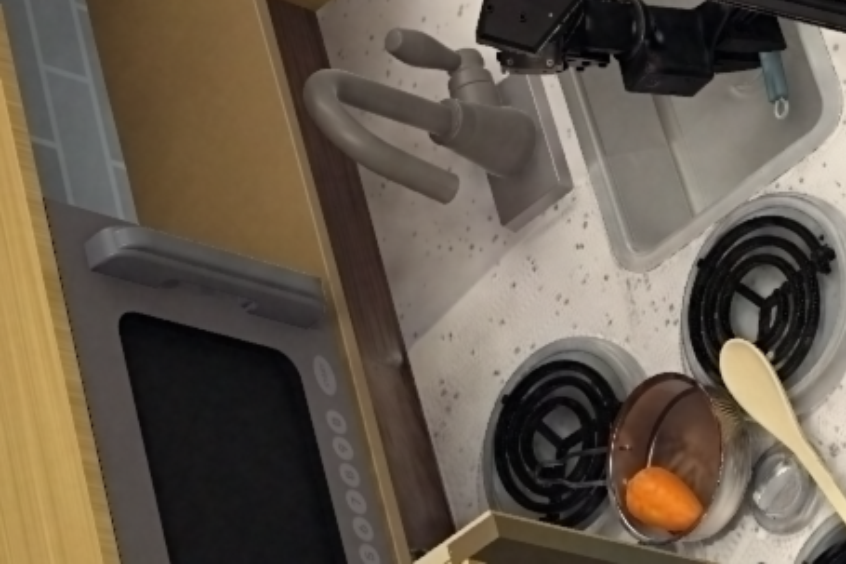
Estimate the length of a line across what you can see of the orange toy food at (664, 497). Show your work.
Real size ~ 3.3 cm
Opposite edges: (641, 521), (682, 480)
Size in the image = sqrt((682 - 641)**2 + (521 - 480)**2) = 58 px
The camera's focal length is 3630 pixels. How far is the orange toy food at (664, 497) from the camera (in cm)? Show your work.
Depth = focal length * real size / size in the image = 3630 * 3.3 / 58 = 206.5 cm
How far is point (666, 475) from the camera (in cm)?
206.3
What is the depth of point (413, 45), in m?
2.20
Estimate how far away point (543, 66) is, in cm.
202.4
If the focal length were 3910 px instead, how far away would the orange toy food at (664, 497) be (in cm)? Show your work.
Depth = focal length * real size / size in the image = 3910 * 3.3 / 58 = 222.5 cm
